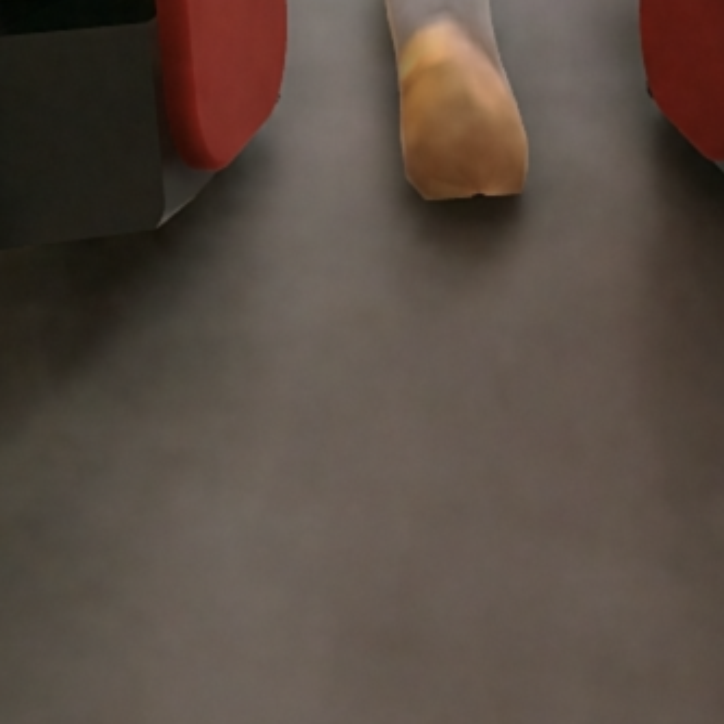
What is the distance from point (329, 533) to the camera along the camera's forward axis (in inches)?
5.25

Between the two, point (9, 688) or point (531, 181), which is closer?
point (9, 688)

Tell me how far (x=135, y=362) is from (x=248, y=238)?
0.019m

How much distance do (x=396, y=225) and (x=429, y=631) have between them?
48mm

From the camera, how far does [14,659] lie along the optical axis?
12.6 centimetres

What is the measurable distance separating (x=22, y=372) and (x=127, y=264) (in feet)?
0.053

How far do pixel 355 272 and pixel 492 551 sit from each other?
36 mm

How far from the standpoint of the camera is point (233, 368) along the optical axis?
147mm

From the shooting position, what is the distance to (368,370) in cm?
14.6

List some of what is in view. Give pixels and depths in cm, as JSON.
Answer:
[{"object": "loose peanut shell", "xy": [442, 33], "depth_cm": 16.8}]

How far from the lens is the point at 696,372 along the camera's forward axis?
0.472 ft

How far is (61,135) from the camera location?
0.128 metres

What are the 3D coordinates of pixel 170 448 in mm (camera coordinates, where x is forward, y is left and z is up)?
(140, 17, -8)

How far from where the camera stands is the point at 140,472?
0.455 ft

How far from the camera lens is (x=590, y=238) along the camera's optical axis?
15.7cm

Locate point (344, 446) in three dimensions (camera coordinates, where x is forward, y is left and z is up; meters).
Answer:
(0.140, 0.001, -0.007)
